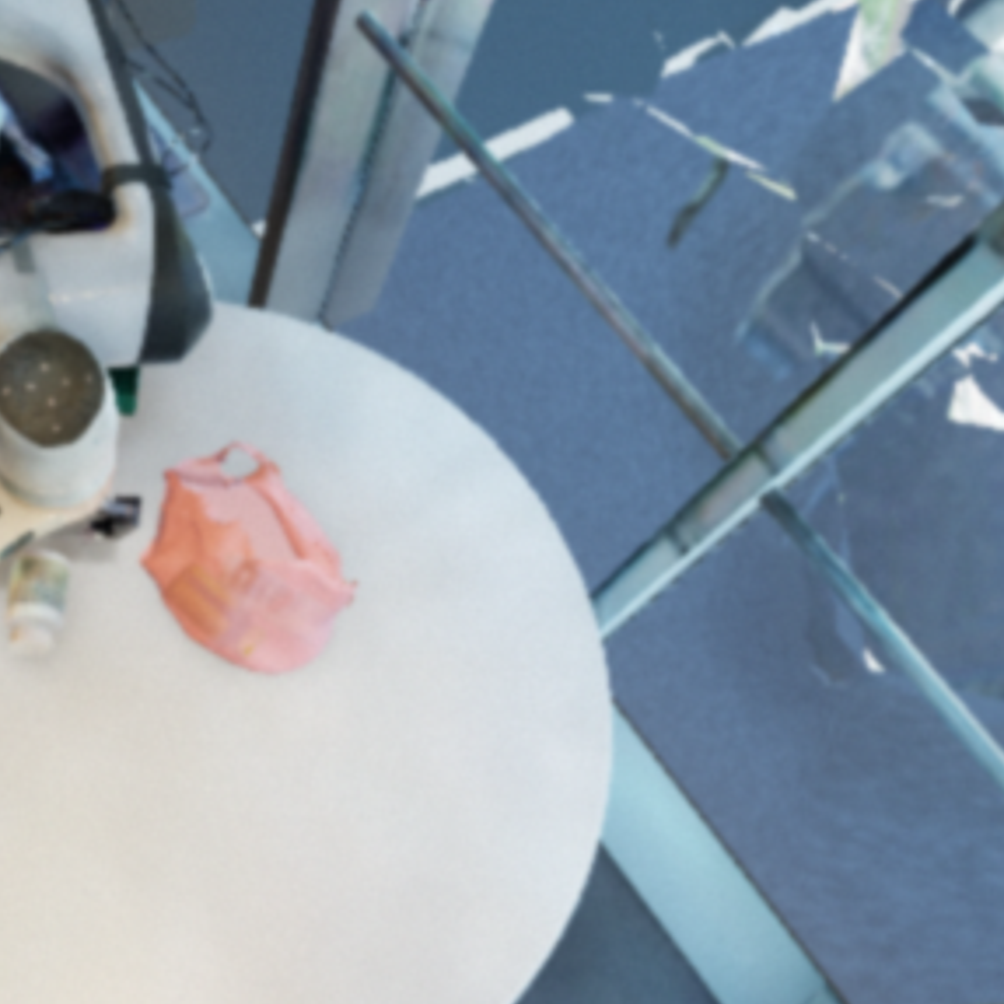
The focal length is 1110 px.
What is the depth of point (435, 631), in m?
1.217
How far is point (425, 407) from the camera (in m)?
1.340
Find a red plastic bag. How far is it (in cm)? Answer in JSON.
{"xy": [208, 526], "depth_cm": 107.4}
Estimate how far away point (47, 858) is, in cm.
102.0
